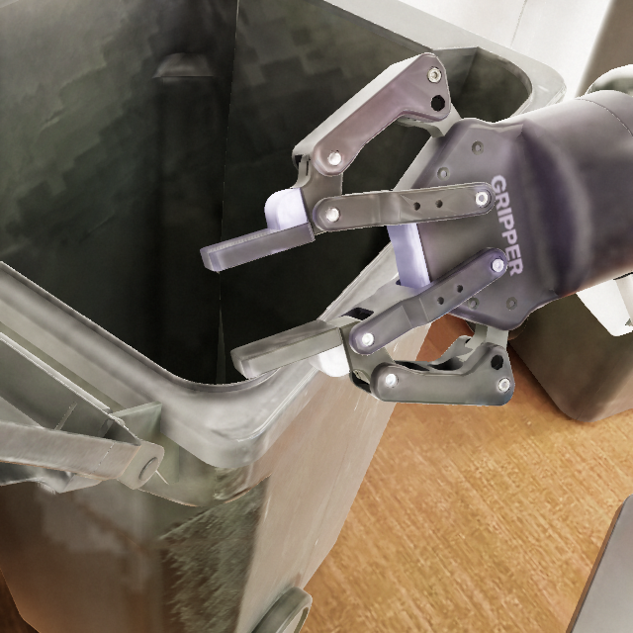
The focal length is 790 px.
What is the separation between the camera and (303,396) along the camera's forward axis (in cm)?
47.8

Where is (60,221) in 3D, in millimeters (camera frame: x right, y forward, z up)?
(-297, 920, 111)

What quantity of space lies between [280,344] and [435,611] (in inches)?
44.03

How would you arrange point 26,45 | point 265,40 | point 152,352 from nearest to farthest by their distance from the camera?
point 26,45, point 265,40, point 152,352

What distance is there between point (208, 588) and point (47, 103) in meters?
0.513

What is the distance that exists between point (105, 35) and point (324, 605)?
0.902 metres

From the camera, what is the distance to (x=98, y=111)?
0.883 metres

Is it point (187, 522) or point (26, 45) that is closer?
point (187, 522)

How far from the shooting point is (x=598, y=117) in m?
0.293

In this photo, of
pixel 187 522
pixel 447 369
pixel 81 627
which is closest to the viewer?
pixel 447 369

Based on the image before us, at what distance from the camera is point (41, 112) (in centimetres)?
80.9

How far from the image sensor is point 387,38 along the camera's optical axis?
0.759m

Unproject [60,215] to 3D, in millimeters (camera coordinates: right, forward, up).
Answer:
(-296, 914, 117)

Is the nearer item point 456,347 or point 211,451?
point 456,347

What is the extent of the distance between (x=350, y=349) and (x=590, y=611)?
29.8cm

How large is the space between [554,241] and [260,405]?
21.4cm

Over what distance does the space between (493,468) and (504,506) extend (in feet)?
0.259

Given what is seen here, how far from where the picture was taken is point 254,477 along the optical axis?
56.8 cm

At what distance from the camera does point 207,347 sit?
4.285 ft

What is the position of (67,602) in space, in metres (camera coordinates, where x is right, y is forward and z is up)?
(-0.299, 0.949, -0.344)

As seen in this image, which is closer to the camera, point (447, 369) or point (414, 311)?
point (414, 311)

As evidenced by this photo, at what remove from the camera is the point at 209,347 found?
1.304 m

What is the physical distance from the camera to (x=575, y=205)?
0.281 m
